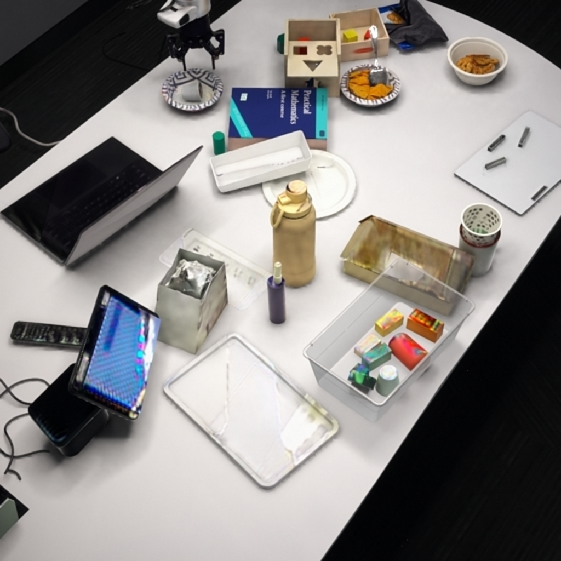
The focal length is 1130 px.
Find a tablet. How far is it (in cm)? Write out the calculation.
Location: (116, 365)
Edges: (59, 450), (146, 307)
Span in pixels = √((146 - 59)² + (450 - 307)²) = 167 px
Physical span ≈ 34.7 cm
Depth = focal length · physical span / span in pixels = 1130 · 34.7 / 167 = 234.8 cm
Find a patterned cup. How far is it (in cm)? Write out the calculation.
Location: (484, 215)
Edges: (481, 203), (481, 245)
Span in pixels = 245 - 203 = 42 px
Physical span ≈ 9.3 cm
Depth = focal length · physical span / span in pixels = 1130 · 9.3 / 42 = 250.2 cm
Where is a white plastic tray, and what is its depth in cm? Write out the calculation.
Location: (267, 157)
Edges: (214, 177), (308, 148)
Span in pixels = √((308 - 214)² + (177 - 148)²) = 98 px
Physical span ≈ 23.4 cm
Depth = focal length · physical span / span in pixels = 1130 · 23.4 / 98 = 269.8 cm
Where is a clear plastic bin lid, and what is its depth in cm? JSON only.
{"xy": [267, 407], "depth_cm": 229.0}
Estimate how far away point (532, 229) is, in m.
2.582
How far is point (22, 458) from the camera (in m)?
2.231
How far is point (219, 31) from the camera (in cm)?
274.2
